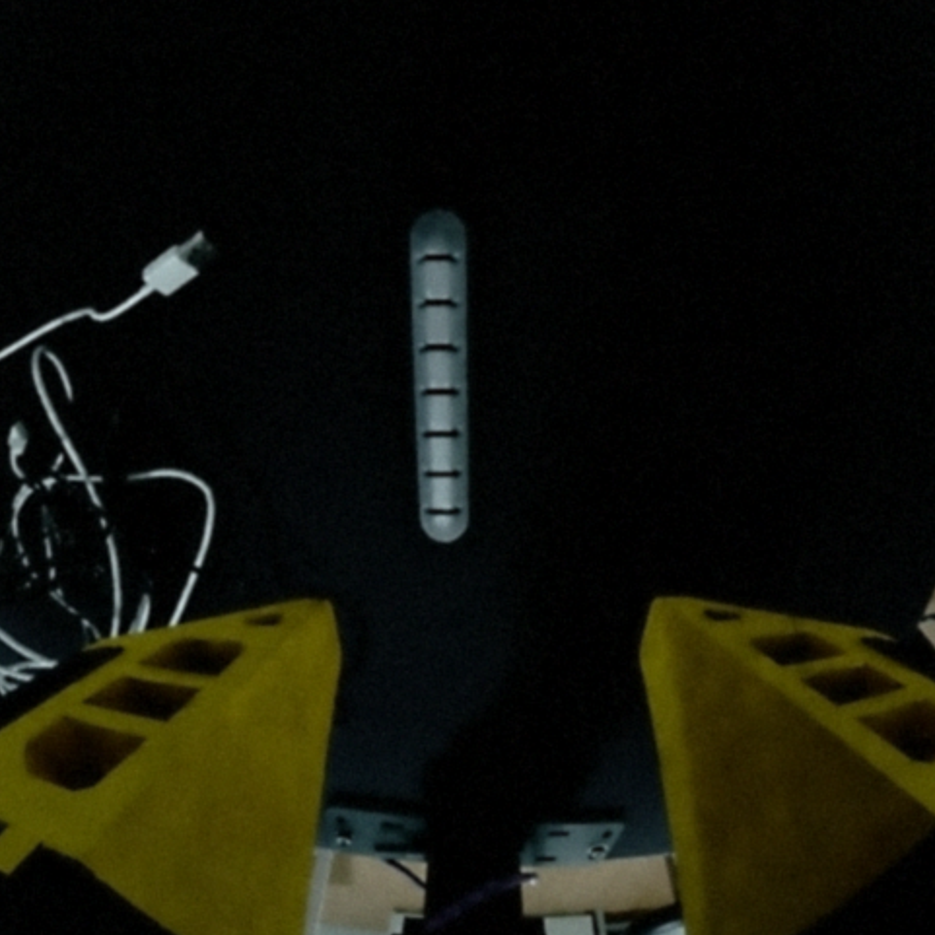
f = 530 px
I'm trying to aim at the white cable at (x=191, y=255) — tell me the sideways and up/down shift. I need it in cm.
Lining the jaws up with the white cable at (x=191, y=255) requires a translation of 10.4cm left and 6.1cm up.
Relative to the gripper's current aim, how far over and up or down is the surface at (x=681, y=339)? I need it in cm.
Relative to where the gripper currently aims, the surface at (x=681, y=339) lies 7.6cm right and 2.6cm up.
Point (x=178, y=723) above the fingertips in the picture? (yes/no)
No.
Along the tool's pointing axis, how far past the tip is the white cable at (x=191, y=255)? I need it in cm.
To be level with the white cable at (x=191, y=255), the gripper must still advance 11.7cm.
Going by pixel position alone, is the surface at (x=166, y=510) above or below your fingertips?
In the picture, the surface at (x=166, y=510) is above the fingertips.
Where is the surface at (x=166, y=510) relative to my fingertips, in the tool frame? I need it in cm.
In the gripper's own frame, the offset from the fingertips to the surface at (x=166, y=510) is 14.1cm left, 4.7cm down and 12.1cm forward.
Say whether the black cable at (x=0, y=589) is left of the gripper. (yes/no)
yes
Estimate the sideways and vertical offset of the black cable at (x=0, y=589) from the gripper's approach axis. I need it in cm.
To center the black cable at (x=0, y=589) on the tool axis, the gripper moves 23.8cm left and 7.2cm down.
